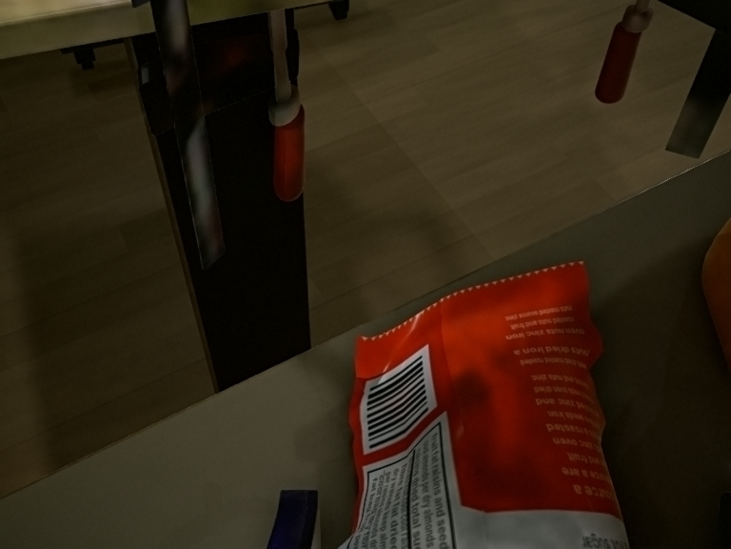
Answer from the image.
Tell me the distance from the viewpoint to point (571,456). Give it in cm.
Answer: That's 14.5 centimeters.
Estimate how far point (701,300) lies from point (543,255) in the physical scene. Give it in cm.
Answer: They're about 4.1 centimeters apart.
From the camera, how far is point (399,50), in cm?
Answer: 169.9 centimeters from the camera.
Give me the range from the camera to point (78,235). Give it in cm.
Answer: Close to 138.6 centimeters.
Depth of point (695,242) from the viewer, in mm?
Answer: Estimated at 217 millimeters.
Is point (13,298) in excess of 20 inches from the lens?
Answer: Yes.
